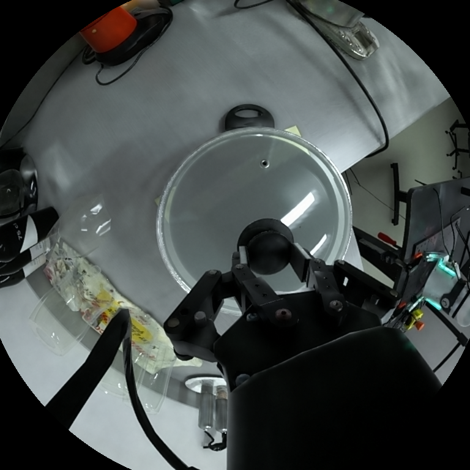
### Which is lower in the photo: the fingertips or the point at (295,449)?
The point at (295,449) is lower in the photo.

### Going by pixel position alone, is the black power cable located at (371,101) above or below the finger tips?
The black power cable located at (371,101) appears above the finger tips in the photo.

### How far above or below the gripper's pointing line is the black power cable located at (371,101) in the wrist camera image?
Just 0.239 metres up.

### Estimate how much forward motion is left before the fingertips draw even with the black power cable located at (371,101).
About 0.104 metres along the axis.

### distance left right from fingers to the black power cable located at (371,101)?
My estimate is 0.219 metres right.

